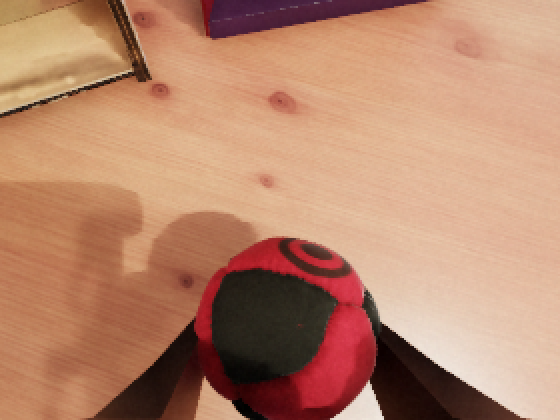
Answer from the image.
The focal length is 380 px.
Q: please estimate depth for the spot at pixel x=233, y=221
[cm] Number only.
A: 20.8
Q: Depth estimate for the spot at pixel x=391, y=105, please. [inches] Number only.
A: 9.2
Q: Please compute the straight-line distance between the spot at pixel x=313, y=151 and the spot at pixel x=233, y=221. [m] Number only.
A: 0.061
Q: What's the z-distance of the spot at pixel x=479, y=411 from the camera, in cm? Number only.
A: 10.1
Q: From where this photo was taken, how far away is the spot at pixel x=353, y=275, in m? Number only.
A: 0.126
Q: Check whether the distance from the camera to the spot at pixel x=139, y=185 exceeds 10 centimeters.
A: Yes
